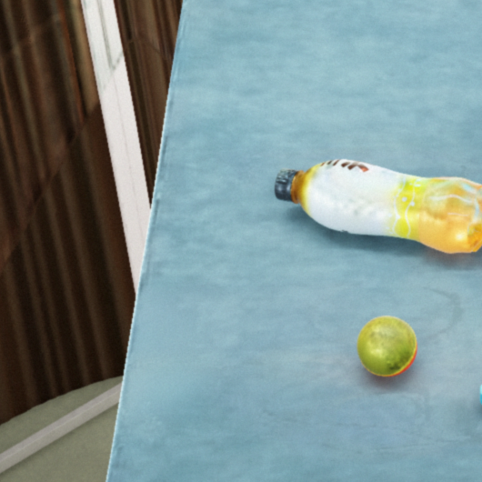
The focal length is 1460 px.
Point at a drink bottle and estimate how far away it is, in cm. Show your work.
Position in the image: (373, 203)
Edges: (385, 235), (398, 172)
Span in pixels = √((398 - 385)² + (235 - 172)²) = 64 px
Physical span ≈ 5.8 cm
Depth = focal length · physical span / span in pixels = 1460 · 5.8 / 64 = 132.3 cm
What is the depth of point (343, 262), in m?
1.32
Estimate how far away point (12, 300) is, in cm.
214.7
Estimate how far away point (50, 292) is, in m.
2.18
